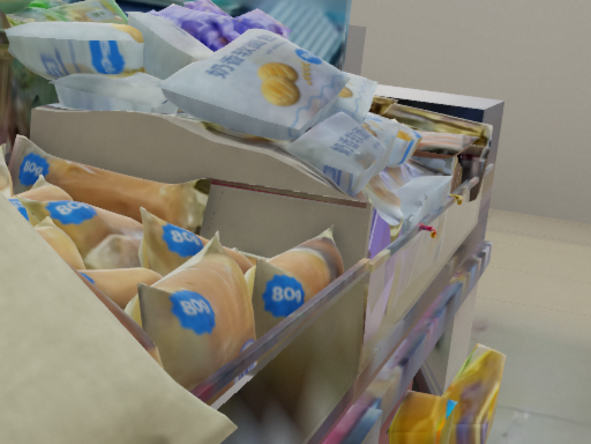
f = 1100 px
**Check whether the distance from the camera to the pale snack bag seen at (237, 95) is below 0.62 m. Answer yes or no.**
No

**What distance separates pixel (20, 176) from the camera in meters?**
0.790 m

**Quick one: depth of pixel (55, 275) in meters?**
0.366 m

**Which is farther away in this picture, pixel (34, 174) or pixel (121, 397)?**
Pixel (34, 174)

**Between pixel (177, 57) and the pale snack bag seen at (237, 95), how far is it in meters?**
0.063 m

